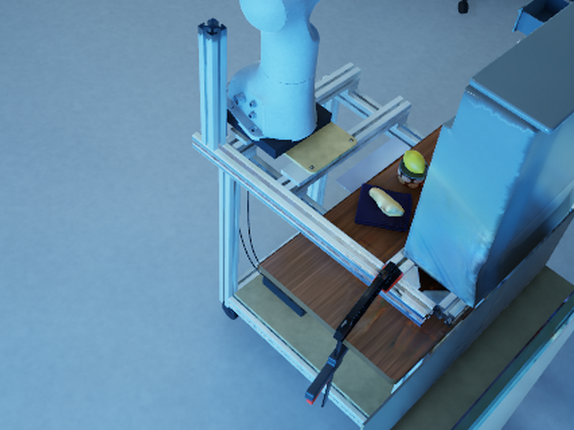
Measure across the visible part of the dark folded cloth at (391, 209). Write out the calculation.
Physical size ≈ 11.3 cm
Endpoints: (357, 202), (411, 213)
Apparent size = √((411 - 357)² + (213 - 202)²) = 55 px
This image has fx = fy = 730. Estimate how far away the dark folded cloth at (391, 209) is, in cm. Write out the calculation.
Distance from the camera = focal length × physical size / apparent size = 730 × 11.3 / 55 = 150.0 cm
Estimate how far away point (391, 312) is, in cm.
135.5
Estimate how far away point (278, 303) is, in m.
2.052
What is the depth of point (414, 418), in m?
1.270
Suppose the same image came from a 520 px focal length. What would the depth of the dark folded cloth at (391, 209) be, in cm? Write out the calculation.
Distance from the camera = focal length × physical size / apparent size = 520 × 11.3 / 55 = 106.8 cm
